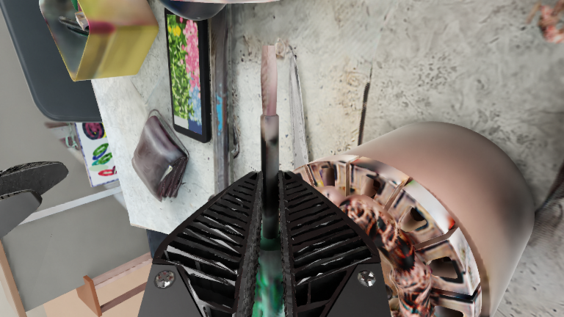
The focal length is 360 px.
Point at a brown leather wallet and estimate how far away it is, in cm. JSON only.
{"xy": [164, 166], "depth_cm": 53.3}
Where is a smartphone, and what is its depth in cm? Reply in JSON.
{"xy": [186, 111], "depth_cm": 48.3}
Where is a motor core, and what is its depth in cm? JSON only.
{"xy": [457, 153], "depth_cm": 21.9}
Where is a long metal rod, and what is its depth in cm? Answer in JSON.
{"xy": [220, 36], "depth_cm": 39.3}
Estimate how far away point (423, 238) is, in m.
0.171
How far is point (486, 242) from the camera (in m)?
0.176
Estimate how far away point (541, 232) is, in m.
0.246
